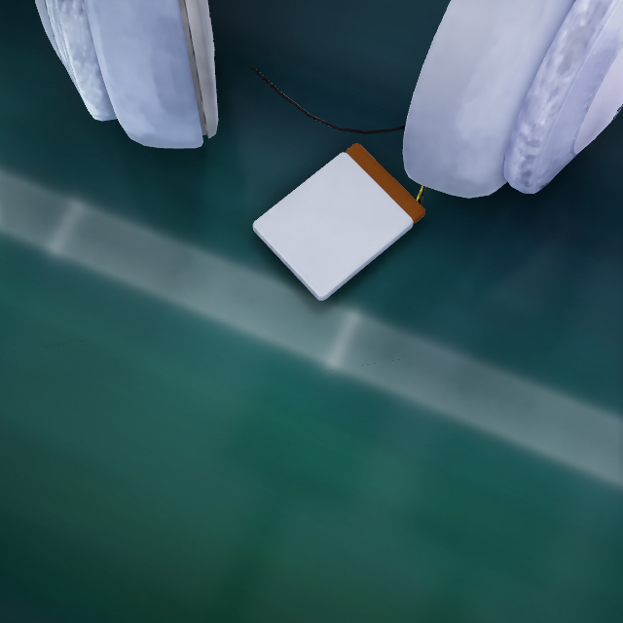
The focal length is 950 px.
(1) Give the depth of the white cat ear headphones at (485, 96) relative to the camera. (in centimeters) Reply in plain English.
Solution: The white cat ear headphones at (485, 96) has a depth from the camera of 21.3 centimetres.
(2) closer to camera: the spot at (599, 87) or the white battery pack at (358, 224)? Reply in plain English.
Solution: Comparing how far the spot at (599, 87) and the white battery pack at (358, 224) are from the camera, the nearer is the spot at (599, 87).
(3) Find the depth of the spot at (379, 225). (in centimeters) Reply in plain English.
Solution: The estimated depth of the spot at (379, 225) from the camera is 27.5 centimetres.
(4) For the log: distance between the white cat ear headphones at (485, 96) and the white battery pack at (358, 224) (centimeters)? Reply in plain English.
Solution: The distance of the white cat ear headphones at (485, 96) from the white battery pack at (358, 224) is about 7.1 centimetres.
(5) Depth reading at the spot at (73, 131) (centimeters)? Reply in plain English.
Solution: The spot at (73, 131) has a depth from the camera of 29.3 centimetres.
